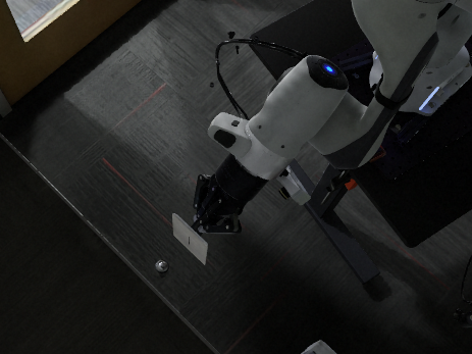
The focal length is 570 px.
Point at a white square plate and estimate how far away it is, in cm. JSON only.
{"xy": [189, 235], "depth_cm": 92.4}
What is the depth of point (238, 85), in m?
2.274
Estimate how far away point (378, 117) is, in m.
0.804
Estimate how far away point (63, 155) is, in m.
2.190
